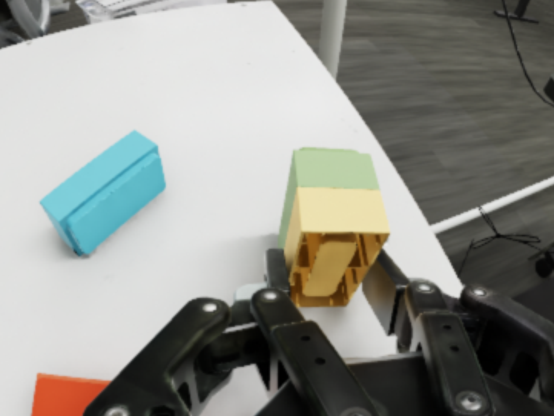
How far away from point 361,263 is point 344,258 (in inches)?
0.60

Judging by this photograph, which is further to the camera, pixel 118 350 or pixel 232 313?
pixel 118 350

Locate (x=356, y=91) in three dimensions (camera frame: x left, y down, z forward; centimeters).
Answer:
(-36.9, -54.0, 174.2)

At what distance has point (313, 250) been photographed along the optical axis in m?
0.150

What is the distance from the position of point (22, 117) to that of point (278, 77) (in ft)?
0.653

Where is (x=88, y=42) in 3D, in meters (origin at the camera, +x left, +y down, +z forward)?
(0.173, -0.158, 0.316)

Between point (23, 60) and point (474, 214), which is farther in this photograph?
point (474, 214)

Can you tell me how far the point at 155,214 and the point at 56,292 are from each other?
68 millimetres

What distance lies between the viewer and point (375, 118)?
162.8 centimetres

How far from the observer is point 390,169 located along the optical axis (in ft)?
0.797

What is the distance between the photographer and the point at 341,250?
144 mm

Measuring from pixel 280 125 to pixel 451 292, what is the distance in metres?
0.149

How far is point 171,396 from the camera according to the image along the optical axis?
0.244 feet

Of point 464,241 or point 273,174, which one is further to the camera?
point 464,241

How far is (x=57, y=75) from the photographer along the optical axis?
0.924 feet

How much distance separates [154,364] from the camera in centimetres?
8.4

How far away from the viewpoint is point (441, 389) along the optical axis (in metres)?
0.072
